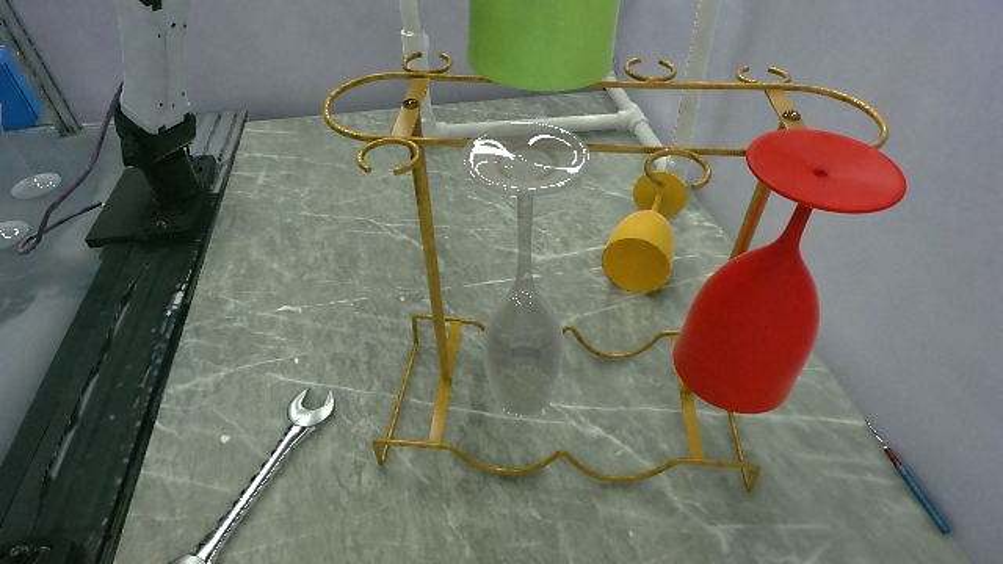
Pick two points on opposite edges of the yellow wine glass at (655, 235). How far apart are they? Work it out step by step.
Actual size ~ 6.8 cm
Endpoints: (623, 220), (675, 244)
Size in the image = sqrt((675 - 623)**2 + (244 - 220)**2) = 57 px
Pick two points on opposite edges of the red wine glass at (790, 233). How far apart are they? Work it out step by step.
Actual size ~ 18.0 cm
Endpoints: (697, 395), (846, 136)
Size in the image = sqrt((846 - 697)**2 + (395 - 136)**2) = 299 px
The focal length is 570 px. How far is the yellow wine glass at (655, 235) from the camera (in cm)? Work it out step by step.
Distance from the camera = focal length * actual size / size in the image = 570 * 6.8 / 57 = 68.0 cm
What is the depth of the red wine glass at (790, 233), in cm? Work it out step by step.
Distance from the camera = focal length * actual size / size in the image = 570 * 18.0 / 299 = 34.3 cm
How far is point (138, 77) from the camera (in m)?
0.66
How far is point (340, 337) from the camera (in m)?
0.65
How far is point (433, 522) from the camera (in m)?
0.50
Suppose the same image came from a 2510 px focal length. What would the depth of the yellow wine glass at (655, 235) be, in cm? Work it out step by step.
Distance from the camera = focal length * actual size / size in the image = 2510 * 6.8 / 57 = 299.4 cm
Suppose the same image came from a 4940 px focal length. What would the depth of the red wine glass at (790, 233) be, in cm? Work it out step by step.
Distance from the camera = focal length * actual size / size in the image = 4940 * 18.0 / 299 = 297.4 cm
